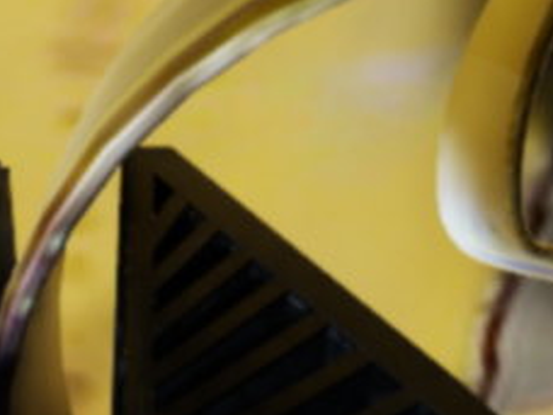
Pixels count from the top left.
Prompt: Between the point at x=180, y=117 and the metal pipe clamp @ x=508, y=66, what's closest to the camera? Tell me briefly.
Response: The metal pipe clamp @ x=508, y=66 is in front.

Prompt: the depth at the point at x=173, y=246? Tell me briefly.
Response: Approximately 76 mm.

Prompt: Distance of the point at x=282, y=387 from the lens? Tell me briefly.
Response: About 67 mm from the camera.

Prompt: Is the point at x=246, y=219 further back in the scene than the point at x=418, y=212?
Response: nope

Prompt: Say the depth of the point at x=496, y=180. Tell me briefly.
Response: The point at x=496, y=180 sits about 125 mm away.

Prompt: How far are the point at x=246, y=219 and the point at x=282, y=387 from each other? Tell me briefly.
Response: It comes to 12 mm.

